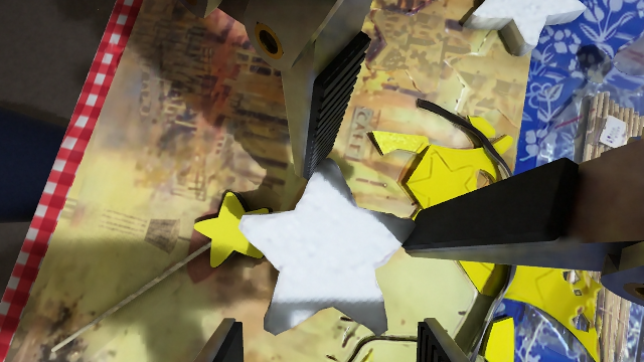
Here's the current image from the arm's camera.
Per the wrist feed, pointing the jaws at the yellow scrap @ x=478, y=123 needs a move up.
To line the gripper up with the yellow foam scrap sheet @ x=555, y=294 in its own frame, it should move 0.152 m right and 0.018 m down.
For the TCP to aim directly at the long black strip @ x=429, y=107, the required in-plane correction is 0.079 m right and 0.111 m up.
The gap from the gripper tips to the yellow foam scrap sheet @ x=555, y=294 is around 0.162 m.
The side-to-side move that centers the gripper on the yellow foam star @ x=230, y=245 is 0.064 m left.
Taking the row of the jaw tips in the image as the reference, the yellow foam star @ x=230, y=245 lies above it.
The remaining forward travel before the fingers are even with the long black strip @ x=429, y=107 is 0.089 m.
